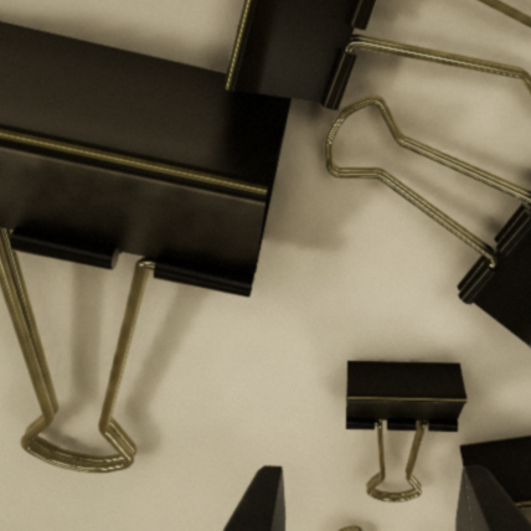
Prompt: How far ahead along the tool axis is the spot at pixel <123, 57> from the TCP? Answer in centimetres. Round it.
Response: 2 centimeters or so.

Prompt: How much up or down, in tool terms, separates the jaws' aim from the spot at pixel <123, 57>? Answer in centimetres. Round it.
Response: Moving 6 centimeters up aligns it.

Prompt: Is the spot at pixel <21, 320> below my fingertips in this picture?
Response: No.

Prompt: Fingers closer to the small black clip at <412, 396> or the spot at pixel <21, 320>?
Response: The answer is the small black clip at <412, 396>.

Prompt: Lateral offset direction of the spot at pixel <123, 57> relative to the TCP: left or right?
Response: Going by the photo, left.

